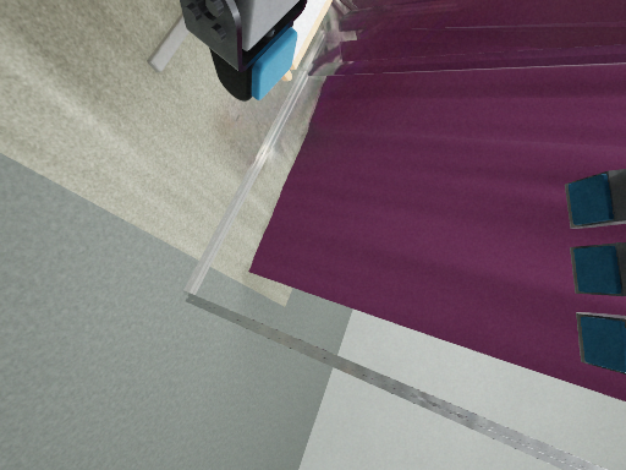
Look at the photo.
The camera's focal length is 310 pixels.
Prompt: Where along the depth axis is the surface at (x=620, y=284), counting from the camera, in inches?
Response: Roughly 5.5 inches

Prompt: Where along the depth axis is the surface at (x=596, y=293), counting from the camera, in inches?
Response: Roughly 5.9 inches

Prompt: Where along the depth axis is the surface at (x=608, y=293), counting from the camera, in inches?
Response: Roughly 5.6 inches

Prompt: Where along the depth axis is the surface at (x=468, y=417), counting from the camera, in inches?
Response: Roughly 33.6 inches

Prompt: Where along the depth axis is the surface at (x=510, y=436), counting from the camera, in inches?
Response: Roughly 31.8 inches

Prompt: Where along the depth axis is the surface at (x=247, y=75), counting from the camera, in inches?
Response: Roughly 3.9 inches

